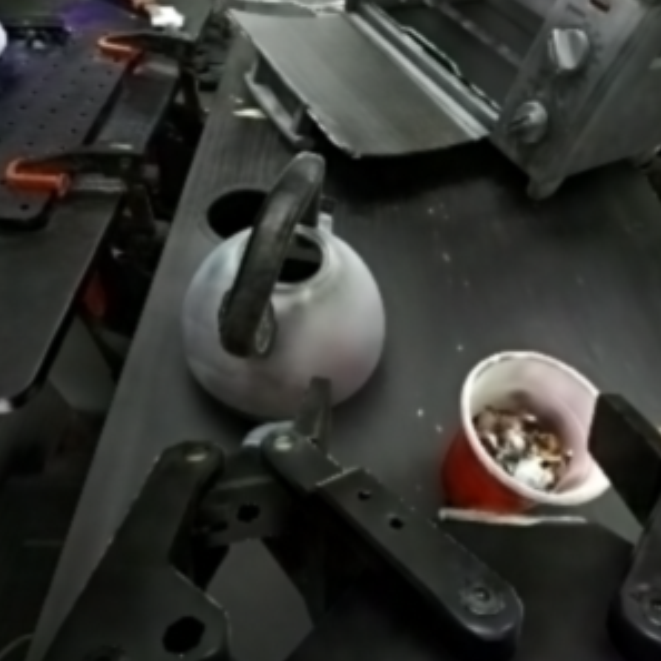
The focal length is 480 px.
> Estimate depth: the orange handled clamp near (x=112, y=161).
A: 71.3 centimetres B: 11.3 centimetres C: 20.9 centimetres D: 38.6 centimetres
D
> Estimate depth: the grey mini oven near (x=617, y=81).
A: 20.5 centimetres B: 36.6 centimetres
B
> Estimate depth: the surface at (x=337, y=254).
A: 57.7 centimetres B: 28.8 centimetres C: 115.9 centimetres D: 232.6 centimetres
B
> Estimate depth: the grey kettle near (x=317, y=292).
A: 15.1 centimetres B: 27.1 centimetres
B
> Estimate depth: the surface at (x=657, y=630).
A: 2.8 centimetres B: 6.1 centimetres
B
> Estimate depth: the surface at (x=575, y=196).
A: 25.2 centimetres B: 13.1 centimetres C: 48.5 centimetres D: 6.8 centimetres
C
